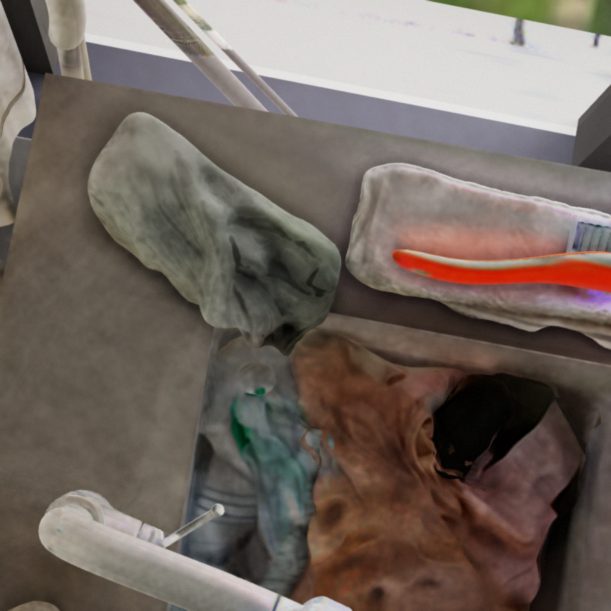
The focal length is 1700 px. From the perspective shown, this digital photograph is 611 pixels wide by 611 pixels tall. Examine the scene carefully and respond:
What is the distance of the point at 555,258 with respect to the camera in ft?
3.911

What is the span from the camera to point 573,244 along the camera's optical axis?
119.7cm

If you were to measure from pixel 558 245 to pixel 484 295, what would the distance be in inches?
2.54

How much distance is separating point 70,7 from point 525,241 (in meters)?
0.366

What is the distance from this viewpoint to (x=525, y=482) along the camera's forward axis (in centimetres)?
132.5

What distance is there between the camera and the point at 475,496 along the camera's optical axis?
1303 millimetres

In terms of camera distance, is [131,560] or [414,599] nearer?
[131,560]

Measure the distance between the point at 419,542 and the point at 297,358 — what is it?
0.168m

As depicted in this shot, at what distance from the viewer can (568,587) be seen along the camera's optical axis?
4.455ft

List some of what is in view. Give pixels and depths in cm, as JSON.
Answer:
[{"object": "black garment", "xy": [469, 423], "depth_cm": 130.8}, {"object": "faucet knob", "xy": [158, 540], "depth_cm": 114.2}, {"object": "white faucet", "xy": [170, 570], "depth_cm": 96.0}, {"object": "long thin pole", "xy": [195, 46], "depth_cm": 145.4}, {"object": "orange brush", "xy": [590, 259], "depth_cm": 118.5}]

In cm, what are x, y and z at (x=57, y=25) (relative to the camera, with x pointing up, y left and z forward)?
(18.6, 16.5, 113.3)

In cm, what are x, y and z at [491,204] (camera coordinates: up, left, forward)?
(7.3, -13.4, 122.8)

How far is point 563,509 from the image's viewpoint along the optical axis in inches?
52.56

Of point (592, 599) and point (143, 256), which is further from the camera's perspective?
point (592, 599)

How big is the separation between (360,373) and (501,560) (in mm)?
182

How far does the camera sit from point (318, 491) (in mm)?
1283

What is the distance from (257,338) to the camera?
3.945ft
